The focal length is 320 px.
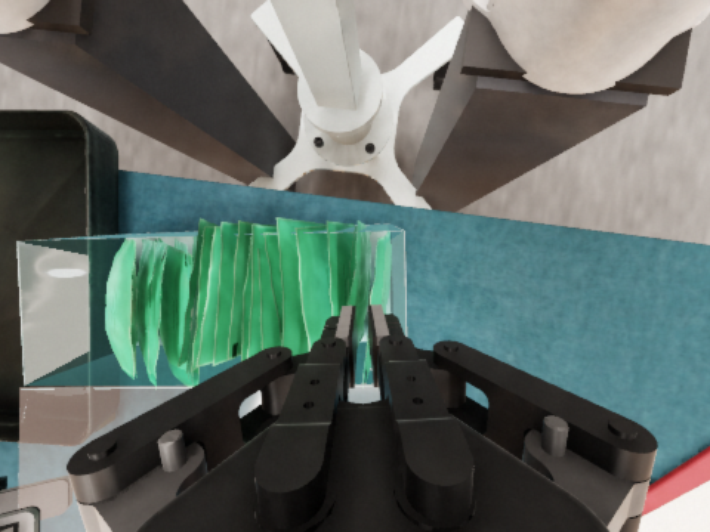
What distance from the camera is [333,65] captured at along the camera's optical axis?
1.579ft

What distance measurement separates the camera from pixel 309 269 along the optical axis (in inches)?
8.10

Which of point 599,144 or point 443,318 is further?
point 599,144

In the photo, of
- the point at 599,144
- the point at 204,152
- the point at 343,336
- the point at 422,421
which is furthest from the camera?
the point at 599,144

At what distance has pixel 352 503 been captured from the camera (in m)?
0.057

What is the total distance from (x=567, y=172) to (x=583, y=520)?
1.115 m

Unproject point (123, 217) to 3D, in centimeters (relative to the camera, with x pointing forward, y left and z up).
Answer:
(29.7, 21.0, 4.3)

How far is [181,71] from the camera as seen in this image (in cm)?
43.6

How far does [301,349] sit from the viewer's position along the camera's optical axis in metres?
0.217

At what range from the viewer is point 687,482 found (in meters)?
0.255

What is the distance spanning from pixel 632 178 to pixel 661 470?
3.172 ft

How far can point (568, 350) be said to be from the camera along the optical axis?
26.6cm

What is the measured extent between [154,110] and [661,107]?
50.56 inches

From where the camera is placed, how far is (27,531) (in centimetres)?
18.5

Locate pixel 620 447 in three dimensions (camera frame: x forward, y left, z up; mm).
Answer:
(64, -56, -38)

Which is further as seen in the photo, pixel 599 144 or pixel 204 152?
pixel 599 144

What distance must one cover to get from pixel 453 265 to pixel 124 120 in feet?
1.792

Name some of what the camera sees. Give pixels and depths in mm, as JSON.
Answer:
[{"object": "green sachet", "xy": [379, 272], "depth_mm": 202}]
